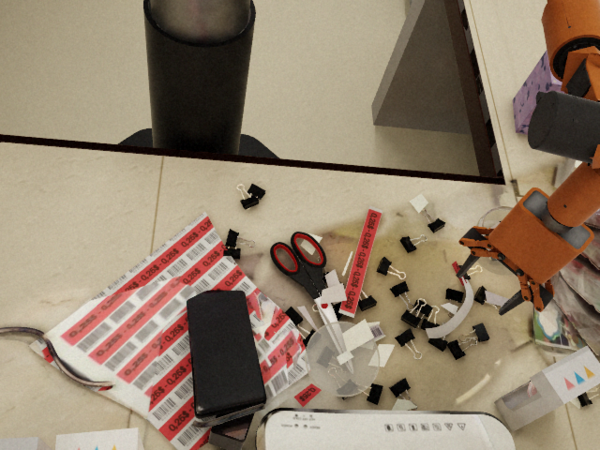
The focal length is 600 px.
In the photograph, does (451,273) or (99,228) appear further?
(451,273)

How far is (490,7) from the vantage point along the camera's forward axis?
1294 millimetres

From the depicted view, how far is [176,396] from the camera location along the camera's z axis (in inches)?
30.37

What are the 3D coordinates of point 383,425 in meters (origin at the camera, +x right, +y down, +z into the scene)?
(0.104, 0.247, 0.740)

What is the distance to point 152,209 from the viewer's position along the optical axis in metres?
0.91

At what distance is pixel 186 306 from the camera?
0.83 meters

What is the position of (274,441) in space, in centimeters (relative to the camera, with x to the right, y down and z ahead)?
(-3.0, 25.3, 70.2)

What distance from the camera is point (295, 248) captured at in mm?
892

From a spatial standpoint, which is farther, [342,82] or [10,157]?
[342,82]

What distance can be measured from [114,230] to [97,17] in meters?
1.55

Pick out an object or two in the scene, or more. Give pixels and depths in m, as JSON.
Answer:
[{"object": "long red price strip", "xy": [365, 240], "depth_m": 0.938}, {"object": "translucent lid", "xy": [348, 374], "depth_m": 0.811}, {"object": "box", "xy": [579, 367], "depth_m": 0.737}]

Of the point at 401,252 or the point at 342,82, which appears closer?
the point at 401,252

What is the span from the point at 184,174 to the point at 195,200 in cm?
5.0

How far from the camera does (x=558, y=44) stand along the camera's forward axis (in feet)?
1.99

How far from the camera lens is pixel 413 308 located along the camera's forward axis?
880 millimetres

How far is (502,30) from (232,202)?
0.72 metres

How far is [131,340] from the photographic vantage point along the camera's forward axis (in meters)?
0.80

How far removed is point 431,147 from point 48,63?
4.390ft
